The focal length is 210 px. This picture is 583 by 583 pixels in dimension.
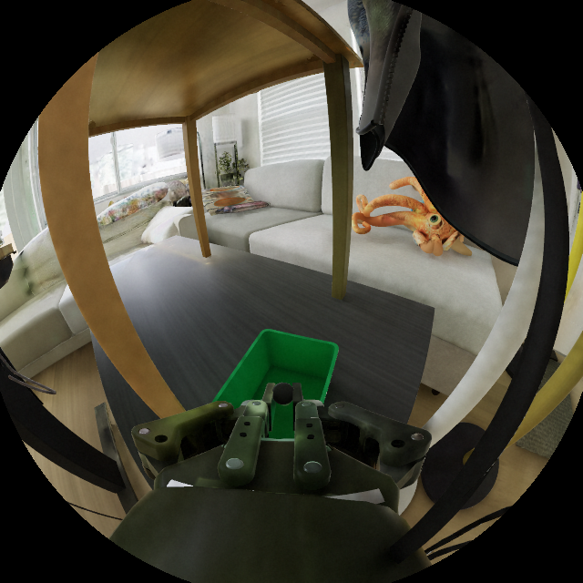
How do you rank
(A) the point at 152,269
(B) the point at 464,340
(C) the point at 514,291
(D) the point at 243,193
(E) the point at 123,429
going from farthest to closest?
1. (D) the point at 243,193
2. (A) the point at 152,269
3. (B) the point at 464,340
4. (E) the point at 123,429
5. (C) the point at 514,291

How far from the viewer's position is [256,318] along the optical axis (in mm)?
421

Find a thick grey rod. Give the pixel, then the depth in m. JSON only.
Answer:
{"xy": [281, 389], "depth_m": 0.133}

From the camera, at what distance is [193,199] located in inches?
24.19

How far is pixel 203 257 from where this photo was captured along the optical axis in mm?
733

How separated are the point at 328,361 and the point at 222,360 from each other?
174 mm

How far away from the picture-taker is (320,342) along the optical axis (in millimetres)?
257

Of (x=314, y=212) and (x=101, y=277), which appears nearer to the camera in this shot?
(x=101, y=277)

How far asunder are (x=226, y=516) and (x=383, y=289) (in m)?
0.62

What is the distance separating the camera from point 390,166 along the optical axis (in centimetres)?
87.8

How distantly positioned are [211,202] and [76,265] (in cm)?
162.4

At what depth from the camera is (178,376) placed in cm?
29.1

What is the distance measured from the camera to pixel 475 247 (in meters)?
0.80

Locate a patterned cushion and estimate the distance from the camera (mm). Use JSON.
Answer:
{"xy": [243, 206], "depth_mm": 1405}

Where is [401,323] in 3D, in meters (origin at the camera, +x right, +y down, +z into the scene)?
(0.220, 0.065, 0.384)

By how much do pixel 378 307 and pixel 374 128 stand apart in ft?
1.14

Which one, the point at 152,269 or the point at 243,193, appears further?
the point at 243,193

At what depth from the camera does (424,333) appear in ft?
1.16

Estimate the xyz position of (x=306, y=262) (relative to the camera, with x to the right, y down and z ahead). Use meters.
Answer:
(0.054, -0.103, 0.753)
